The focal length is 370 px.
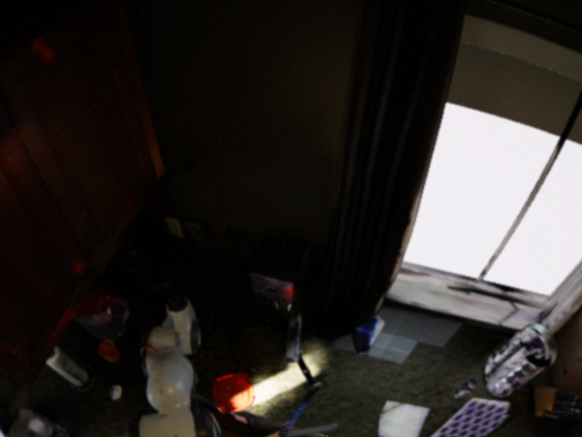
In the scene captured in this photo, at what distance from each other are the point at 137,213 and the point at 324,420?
1039mm

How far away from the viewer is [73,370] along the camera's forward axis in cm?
120.4

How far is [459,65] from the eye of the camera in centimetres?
91.8

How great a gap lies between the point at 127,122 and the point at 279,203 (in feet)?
2.00

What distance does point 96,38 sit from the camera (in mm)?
839

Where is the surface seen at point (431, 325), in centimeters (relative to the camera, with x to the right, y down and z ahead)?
(63.6, 47.8, 154.8)

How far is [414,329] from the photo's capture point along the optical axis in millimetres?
1539

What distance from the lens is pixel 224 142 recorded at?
1.22 m

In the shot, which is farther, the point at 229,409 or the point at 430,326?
the point at 430,326

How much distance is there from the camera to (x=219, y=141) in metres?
1.23

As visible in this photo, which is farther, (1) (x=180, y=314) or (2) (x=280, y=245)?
(2) (x=280, y=245)

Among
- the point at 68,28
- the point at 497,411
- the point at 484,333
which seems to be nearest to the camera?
the point at 68,28

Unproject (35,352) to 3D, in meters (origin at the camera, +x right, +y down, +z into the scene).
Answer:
(-0.723, 0.376, 0.831)

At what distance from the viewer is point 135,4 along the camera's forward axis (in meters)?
0.91

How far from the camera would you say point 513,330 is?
58.48 inches

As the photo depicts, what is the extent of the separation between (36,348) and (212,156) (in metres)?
0.86

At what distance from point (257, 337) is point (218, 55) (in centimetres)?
110.3
